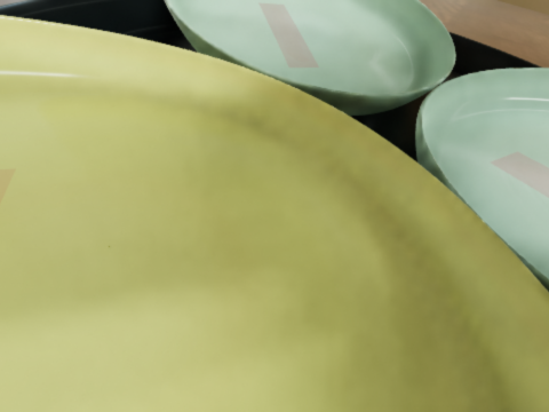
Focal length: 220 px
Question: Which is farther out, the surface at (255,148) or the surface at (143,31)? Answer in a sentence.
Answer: Of the two, the surface at (255,148) and the surface at (143,31), the farther is the surface at (143,31).

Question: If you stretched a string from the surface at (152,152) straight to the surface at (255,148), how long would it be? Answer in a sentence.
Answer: distance from the surface at (152,152) to the surface at (255,148) is roughly 3.6 cm

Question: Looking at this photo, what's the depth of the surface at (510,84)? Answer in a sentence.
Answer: The distance between the camera and the surface at (510,84) comes out to 12.7 cm.

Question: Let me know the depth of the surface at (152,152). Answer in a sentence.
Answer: From the viewpoint of this photo, the surface at (152,152) is 7.1 cm away.

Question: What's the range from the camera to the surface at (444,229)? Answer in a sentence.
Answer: From the viewpoint of this photo, the surface at (444,229) is 6.3 cm away.

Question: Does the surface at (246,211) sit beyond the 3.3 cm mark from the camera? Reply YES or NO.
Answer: YES.

